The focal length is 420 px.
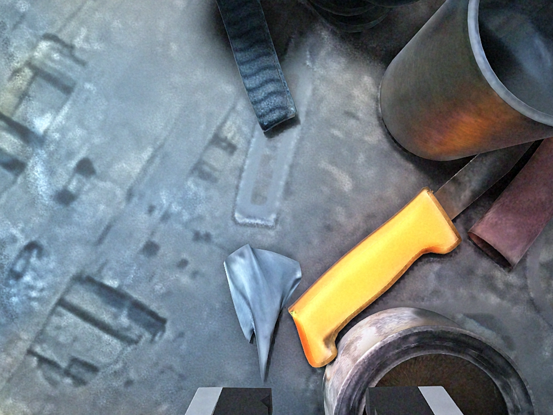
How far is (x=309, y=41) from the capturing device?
0.260m

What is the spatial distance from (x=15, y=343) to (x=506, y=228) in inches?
11.81

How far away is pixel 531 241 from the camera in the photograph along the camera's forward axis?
0.251 m

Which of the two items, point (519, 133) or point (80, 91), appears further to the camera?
point (80, 91)

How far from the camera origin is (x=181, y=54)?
0.256 metres

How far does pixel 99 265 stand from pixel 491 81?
22.6 cm

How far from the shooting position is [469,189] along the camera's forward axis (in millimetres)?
253

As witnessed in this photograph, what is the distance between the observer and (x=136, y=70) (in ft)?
0.835

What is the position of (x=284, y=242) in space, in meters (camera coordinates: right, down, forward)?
(0.005, 0.022, 0.259)

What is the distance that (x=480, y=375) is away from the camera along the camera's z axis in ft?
0.844

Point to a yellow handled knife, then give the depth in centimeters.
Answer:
(363, 276), 24.4 centimeters

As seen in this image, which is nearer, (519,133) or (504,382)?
(519,133)

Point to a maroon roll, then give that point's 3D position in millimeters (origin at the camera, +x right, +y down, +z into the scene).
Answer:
(534, 196), at (152, -7, 247)

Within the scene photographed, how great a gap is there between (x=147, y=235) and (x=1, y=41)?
14.4 cm

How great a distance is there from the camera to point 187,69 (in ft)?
0.840

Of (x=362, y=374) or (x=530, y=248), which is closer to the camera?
(x=362, y=374)

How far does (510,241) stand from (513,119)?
0.117m

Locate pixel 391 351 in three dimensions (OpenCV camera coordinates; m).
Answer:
(0.060, 0.075, 0.218)

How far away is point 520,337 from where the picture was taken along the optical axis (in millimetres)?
266

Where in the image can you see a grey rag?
(262, 285)
